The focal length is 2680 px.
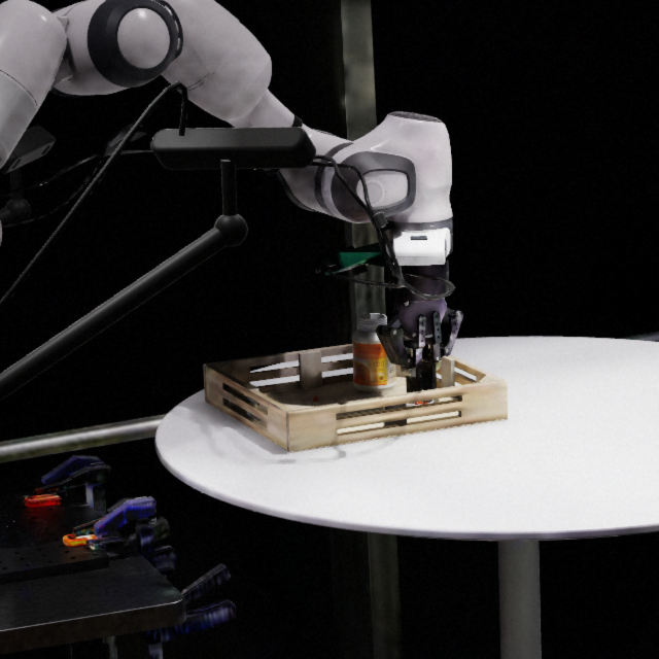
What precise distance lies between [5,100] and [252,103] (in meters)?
0.350

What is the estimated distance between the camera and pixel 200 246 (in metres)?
2.636

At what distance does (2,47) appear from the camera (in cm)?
297.6

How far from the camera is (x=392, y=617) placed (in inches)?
164.67

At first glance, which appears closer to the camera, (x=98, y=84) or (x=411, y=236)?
(x=98, y=84)

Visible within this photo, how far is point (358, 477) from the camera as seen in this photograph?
3131 mm

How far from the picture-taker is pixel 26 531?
3.039m

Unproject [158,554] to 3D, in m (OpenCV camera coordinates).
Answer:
(-0.207, 0.272, 3.230)

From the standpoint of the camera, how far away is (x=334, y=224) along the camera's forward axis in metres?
4.099

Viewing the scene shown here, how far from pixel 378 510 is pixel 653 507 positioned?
30.7 cm

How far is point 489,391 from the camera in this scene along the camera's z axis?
333.7cm

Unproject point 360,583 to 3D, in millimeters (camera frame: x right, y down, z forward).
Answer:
(49, 398, 4193)

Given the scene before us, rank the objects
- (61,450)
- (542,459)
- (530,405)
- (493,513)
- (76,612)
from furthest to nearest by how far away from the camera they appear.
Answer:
(61,450), (530,405), (542,459), (493,513), (76,612)

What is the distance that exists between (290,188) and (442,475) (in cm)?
45.8

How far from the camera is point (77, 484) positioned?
3151 mm

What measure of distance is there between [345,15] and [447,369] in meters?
0.731

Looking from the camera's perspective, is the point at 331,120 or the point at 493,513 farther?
the point at 331,120
